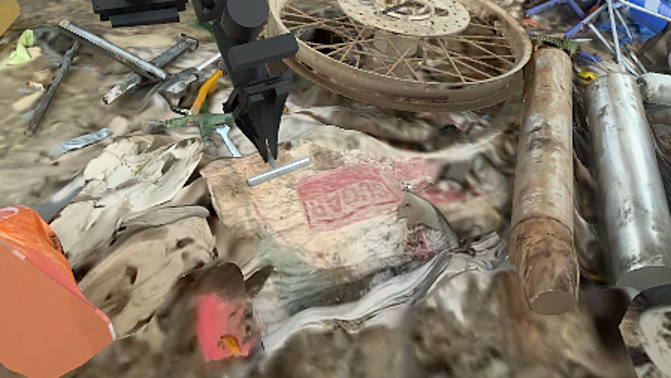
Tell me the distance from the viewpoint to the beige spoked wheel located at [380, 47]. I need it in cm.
137.4 centimetres
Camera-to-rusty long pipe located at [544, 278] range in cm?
97.4 centimetres
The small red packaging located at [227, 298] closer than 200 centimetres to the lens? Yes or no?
Yes
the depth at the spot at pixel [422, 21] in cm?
132.5 centimetres
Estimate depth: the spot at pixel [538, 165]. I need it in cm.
112.8 centimetres
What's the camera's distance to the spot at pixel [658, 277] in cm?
101.5 centimetres
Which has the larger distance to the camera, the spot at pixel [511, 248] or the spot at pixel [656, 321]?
The spot at pixel [511, 248]
